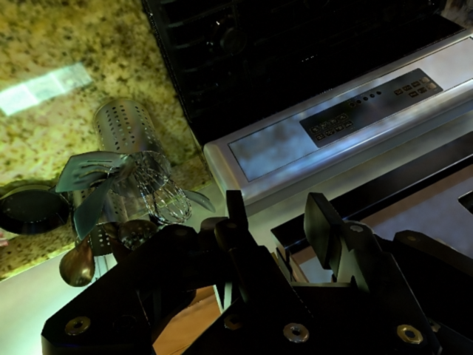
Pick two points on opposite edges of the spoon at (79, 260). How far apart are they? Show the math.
Real span ≈ 7.2 cm
Edge pixels: (59, 264), (93, 258)
Span in pixels = √((93 - 59)² + (264 - 258)²) = 35 px
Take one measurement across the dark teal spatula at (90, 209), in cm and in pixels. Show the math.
Real span ≈ 12.2 cm
Edge pixels: (76, 231), (113, 174)
Span in pixels = √((113 - 76)² + (231 - 174)²) = 68 px
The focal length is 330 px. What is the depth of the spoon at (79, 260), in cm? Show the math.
Distance from the camera = focal length · real span / span in pixels = 330 · 7.2 / 35 = 67.9 cm
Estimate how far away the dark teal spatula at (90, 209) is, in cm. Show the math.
Distance from the camera = focal length · real span / span in pixels = 330 · 12.2 / 68 = 59.2 cm
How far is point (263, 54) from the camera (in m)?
0.813
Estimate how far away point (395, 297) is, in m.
0.084
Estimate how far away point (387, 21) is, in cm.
87.4
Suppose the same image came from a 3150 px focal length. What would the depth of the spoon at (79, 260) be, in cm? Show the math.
Distance from the camera = focal length · real span / span in pixels = 3150 · 7.2 / 35 = 648.0 cm
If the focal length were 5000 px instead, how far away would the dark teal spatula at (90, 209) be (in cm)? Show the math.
Distance from the camera = focal length · real span / span in pixels = 5000 · 12.2 / 68 = 897.1 cm
